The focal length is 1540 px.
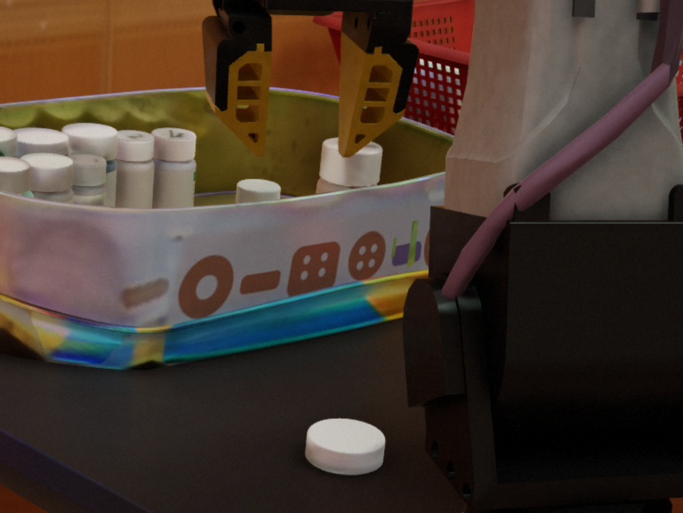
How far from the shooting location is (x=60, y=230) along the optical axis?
69.8 cm

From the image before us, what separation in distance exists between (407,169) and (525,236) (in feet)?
1.61

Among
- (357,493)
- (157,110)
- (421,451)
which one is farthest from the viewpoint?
(157,110)

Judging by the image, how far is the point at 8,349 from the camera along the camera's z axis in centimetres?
72.0

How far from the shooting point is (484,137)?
1.491ft

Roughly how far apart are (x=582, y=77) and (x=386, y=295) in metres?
0.37

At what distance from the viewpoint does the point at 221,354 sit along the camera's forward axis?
2.434ft

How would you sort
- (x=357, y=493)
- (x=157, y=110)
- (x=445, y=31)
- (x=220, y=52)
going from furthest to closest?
(x=445, y=31)
(x=157, y=110)
(x=220, y=52)
(x=357, y=493)

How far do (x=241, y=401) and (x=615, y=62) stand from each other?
1.012ft

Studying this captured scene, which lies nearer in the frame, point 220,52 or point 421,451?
point 421,451

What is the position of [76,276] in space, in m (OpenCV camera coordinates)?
(-0.121, 0.009, 0.704)

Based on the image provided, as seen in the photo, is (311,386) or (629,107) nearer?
(629,107)

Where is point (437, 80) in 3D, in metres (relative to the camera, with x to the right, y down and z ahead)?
(0.071, -0.131, 1.149)

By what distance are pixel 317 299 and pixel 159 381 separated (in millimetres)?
99

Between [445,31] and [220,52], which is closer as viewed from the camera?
[220,52]

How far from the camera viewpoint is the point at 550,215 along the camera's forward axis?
17.34 inches

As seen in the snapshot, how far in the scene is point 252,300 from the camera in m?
0.74

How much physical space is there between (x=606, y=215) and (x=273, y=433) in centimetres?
26.2

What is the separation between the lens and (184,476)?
624 mm

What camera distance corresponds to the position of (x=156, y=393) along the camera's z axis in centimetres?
69.7

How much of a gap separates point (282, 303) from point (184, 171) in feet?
0.64

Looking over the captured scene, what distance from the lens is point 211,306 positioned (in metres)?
0.73

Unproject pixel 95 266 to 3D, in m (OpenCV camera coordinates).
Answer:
(-0.112, 0.005, 0.702)
